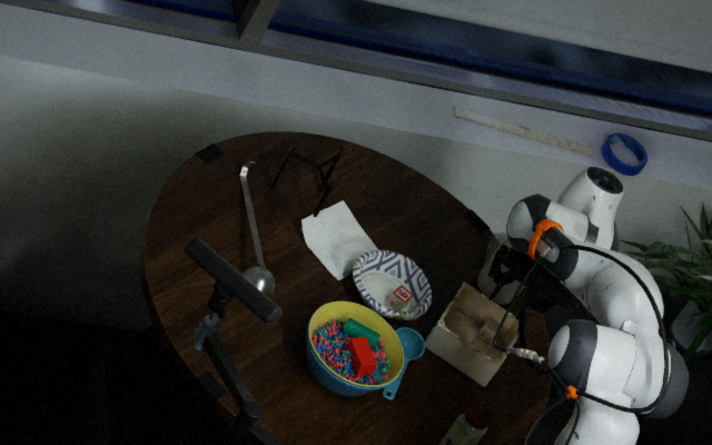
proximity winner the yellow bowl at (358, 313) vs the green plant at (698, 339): the yellow bowl
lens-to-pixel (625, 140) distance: 18 ft
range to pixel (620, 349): 13 ft
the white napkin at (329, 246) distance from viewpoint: 15 ft
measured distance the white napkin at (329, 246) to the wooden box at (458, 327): 1 ft
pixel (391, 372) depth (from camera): 14 ft
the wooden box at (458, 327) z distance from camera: 15 ft
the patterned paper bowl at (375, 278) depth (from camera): 15 ft
